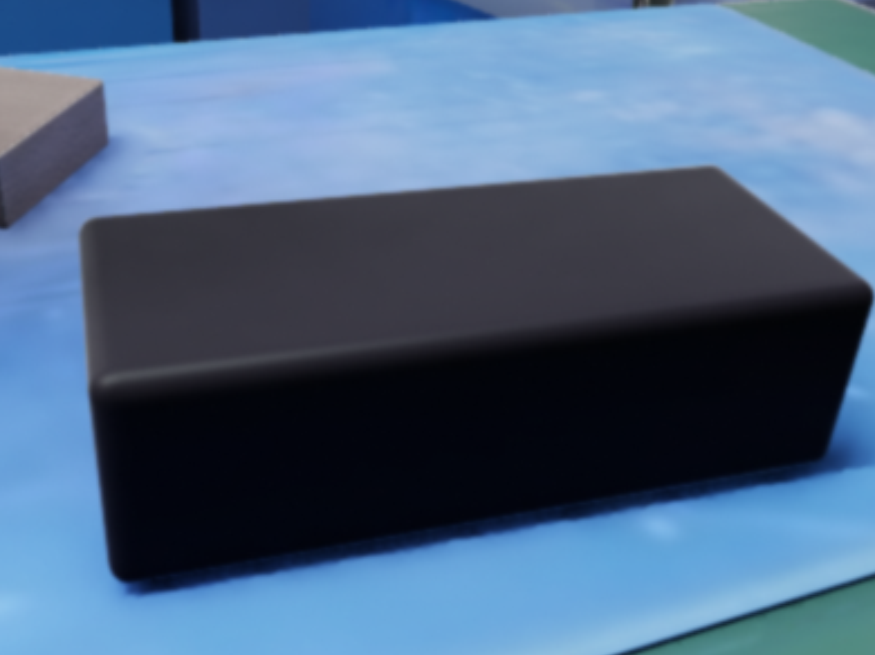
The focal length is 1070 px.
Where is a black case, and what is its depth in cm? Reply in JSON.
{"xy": [698, 286], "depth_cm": 21.1}
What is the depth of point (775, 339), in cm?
21.3
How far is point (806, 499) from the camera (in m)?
0.229
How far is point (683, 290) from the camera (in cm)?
20.9
